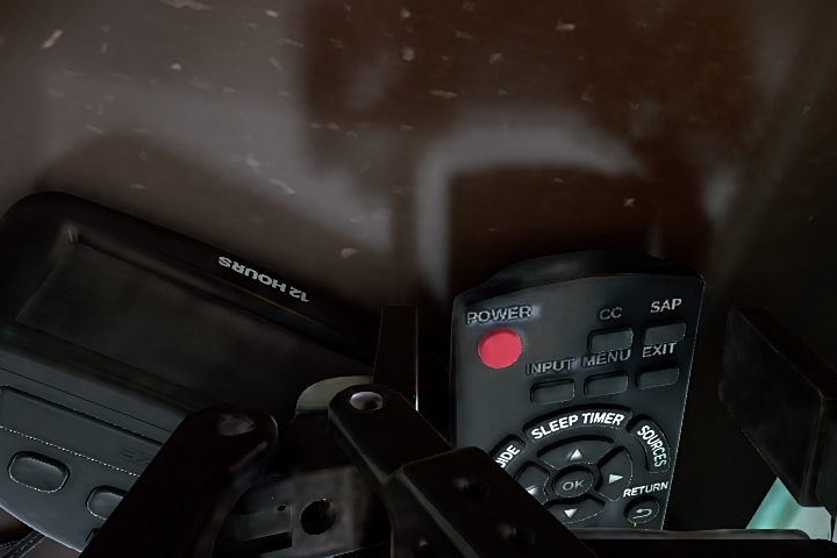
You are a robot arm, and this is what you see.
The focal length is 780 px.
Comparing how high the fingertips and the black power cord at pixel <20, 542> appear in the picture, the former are higher.
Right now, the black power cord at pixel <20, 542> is 156 millimetres from the gripper tips.
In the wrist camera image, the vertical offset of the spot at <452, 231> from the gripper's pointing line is 21 millimetres up.
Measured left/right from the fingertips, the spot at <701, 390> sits 38 millimetres to the right.
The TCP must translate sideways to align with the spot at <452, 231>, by 24 millimetres to the left.
